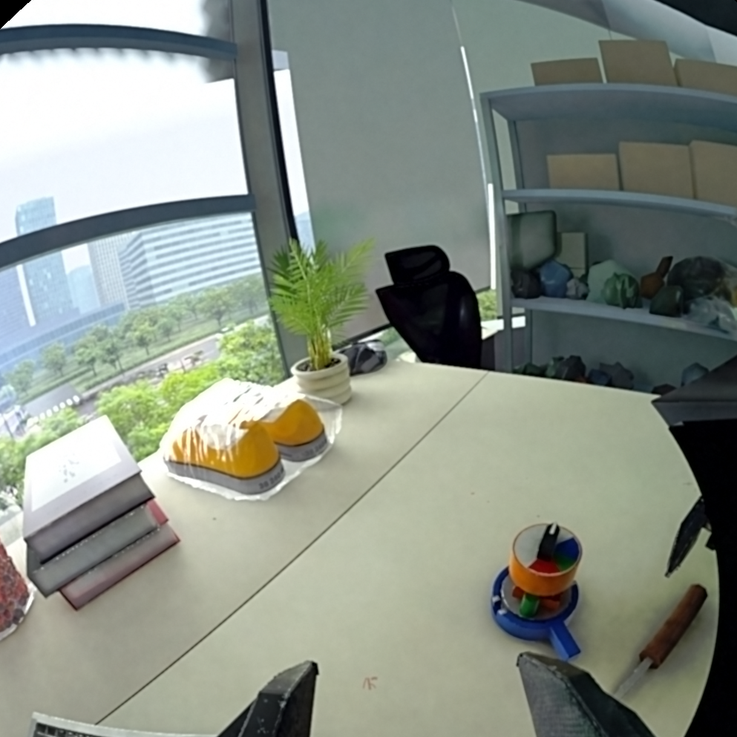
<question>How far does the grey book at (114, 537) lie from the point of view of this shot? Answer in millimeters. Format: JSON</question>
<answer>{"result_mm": 300}</answer>
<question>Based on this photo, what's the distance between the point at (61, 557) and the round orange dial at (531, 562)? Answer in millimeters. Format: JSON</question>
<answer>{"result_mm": 432}</answer>
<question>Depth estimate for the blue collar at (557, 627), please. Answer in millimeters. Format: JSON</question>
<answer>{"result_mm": 190}</answer>
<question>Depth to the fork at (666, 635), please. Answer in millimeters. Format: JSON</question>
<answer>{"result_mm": 149}</answer>
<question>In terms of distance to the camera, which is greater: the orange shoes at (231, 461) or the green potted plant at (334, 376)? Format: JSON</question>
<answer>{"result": "green potted plant"}</answer>
